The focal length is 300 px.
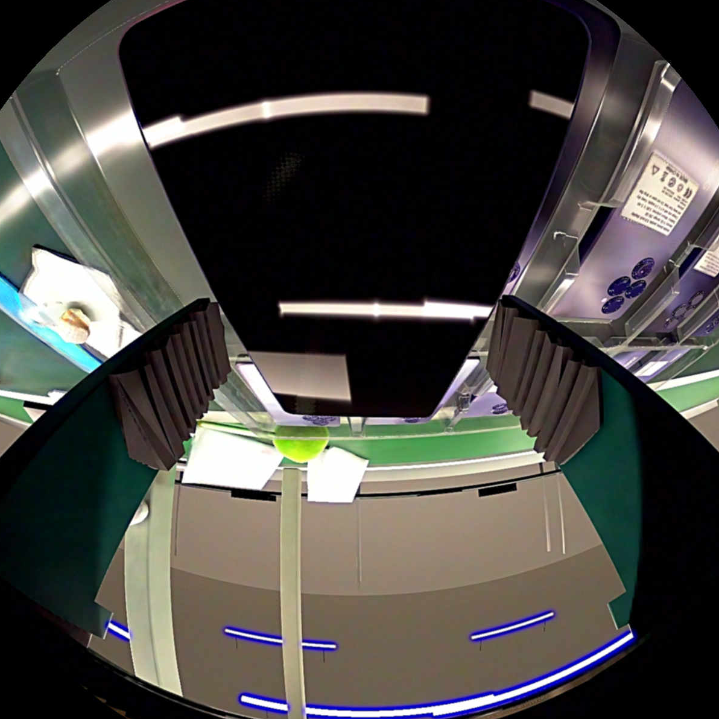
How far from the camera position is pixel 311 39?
0.93 inches

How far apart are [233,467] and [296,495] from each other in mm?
328

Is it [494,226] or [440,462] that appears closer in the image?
[494,226]

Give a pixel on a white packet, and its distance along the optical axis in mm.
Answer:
[343,478], 604 mm

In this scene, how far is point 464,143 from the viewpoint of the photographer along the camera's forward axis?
0.126 ft

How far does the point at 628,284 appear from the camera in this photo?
125 millimetres

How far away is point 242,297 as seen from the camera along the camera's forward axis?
0.244 feet

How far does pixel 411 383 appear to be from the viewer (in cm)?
11.6

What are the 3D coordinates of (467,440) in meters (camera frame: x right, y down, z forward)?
(0.221, 0.165, 0.565)

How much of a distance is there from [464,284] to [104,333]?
0.26m

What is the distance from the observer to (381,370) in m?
0.11

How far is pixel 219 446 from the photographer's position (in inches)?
18.35

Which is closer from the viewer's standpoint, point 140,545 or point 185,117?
point 185,117

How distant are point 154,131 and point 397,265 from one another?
0.06 m

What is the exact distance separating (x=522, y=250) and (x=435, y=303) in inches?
1.05

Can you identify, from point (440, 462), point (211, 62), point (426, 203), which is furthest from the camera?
point (440, 462)

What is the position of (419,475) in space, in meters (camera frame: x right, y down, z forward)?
(0.230, 0.441, 1.057)

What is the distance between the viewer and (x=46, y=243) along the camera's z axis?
0.10 m
